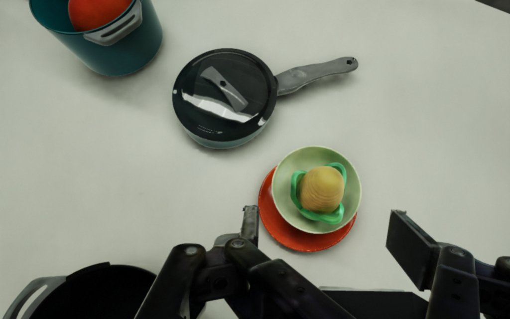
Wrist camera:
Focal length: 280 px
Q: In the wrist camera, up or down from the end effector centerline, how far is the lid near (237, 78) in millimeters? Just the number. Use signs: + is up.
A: +86
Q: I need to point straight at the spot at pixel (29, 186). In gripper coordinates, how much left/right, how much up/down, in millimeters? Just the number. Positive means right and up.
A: -293, -29
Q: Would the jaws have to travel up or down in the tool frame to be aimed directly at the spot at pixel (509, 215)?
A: down
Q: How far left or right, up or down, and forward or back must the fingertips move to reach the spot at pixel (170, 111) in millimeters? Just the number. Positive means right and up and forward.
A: -145, +49, +177
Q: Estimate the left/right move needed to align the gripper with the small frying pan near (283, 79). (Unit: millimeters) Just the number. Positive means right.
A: -12
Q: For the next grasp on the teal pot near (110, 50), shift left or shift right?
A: left
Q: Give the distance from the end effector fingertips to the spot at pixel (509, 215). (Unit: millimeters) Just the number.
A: 249
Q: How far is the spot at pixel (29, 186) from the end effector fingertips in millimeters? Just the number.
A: 322
